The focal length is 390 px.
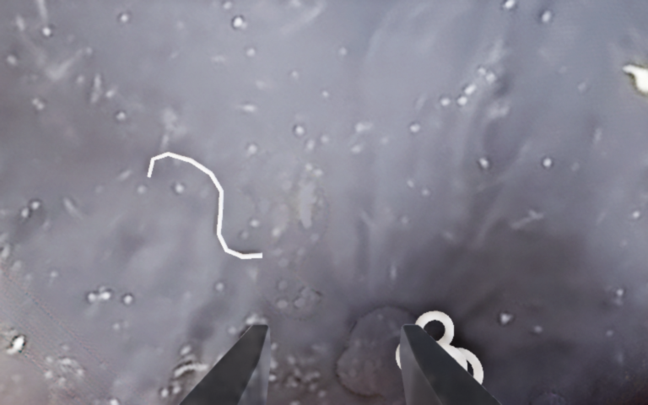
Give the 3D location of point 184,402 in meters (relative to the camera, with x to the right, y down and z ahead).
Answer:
(-0.024, 0.035, 0.067)

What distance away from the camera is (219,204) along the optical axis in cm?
15.5

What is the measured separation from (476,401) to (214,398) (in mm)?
46

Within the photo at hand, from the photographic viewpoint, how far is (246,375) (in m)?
0.075

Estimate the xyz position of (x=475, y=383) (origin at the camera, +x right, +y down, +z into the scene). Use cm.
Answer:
(2.8, 3.4, 7.3)

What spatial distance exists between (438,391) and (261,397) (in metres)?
0.038

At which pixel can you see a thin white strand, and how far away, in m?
[220, 201], 0.155 m

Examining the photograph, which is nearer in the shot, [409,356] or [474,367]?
[409,356]

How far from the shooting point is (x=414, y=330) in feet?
0.299

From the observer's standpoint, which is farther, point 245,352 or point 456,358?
point 456,358

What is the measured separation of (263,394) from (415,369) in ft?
0.112

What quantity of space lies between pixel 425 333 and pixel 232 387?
45 millimetres

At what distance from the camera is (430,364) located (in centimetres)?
7.8

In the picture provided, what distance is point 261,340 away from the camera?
0.087m

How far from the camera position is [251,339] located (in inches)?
3.44

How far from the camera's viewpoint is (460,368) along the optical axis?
0.253 feet

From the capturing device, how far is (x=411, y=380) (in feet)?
0.278
